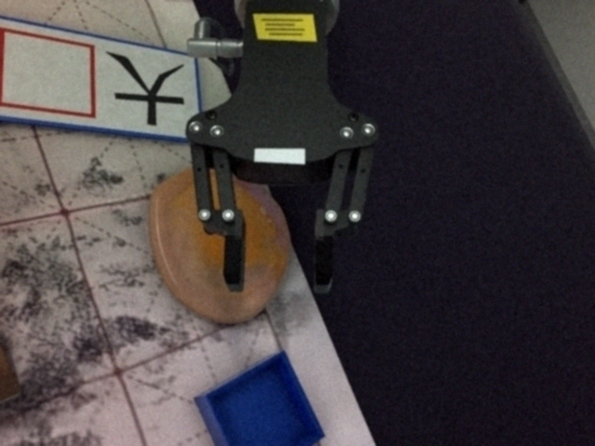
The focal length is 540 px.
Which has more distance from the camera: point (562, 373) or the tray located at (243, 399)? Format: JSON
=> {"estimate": "point (562, 373)"}
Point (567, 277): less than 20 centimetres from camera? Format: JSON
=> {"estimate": false}
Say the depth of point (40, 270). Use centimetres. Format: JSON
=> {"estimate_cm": 30.5}
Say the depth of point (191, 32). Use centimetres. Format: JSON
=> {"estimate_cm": 41.1}
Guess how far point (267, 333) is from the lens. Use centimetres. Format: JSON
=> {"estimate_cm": 36.0}
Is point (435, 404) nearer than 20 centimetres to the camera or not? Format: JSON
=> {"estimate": false}
